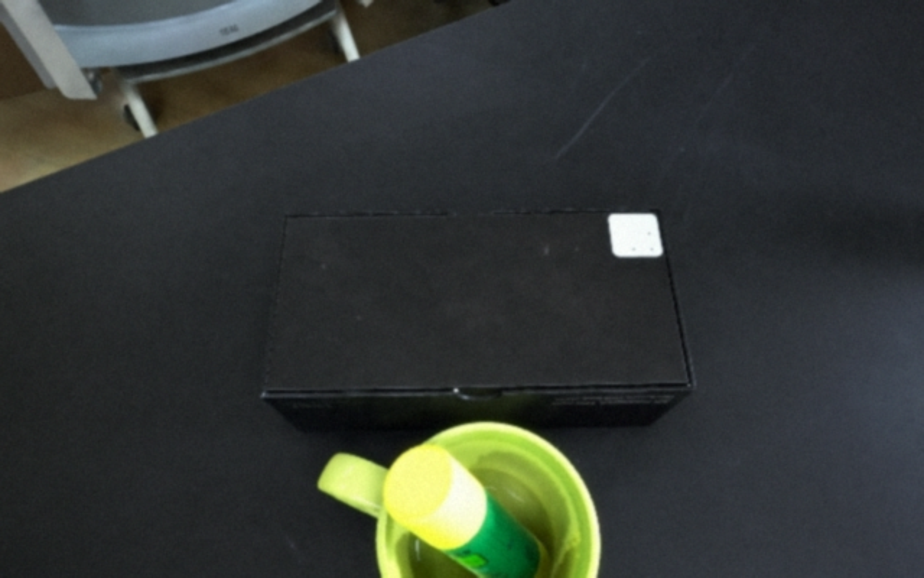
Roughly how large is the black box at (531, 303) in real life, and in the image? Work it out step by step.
Physical size ≈ 19.4 cm
Opposite edges: (275, 308), (672, 301)
Size in pixels = √((672 - 275)² + (308 - 301)²) = 397 px
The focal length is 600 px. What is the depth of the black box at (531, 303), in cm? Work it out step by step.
Distance = focal length × physical size / size in pixels = 600 × 19.4 / 397 = 29.3 cm
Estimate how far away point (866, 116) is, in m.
0.45
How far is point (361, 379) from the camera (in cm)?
27.7
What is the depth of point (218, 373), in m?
0.36
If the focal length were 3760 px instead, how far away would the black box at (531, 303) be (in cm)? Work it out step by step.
Distance = focal length × physical size / size in pixels = 3760 × 19.4 / 397 = 183.7 cm
